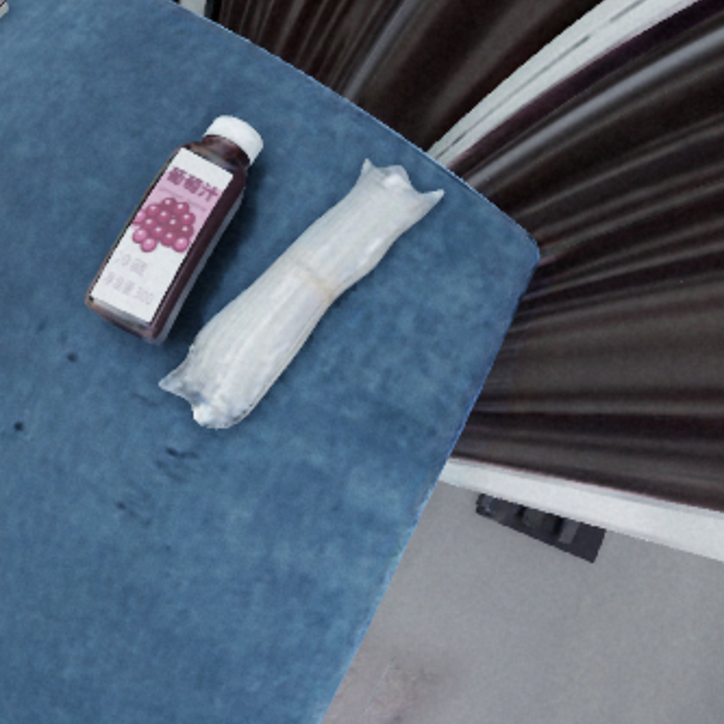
Please tell me the depth of the dark juice bottle at pixel (127, 292) as seen from the camera. -> 296mm
please estimate depth for the point at (181, 172) -> 310mm
Report the depth value at the point at (320, 466). -> 372mm
What depth does the camera see the point at (248, 692) at? -> 339mm
Estimate the camera's range to the point at (179, 129). -> 360mm
The point at (122, 335) is how far from the dark juice bottle at pixel (127, 292)? -> 54mm
Give the 3D distance separating the point at (179, 129) and the point at (272, 231). -> 110mm
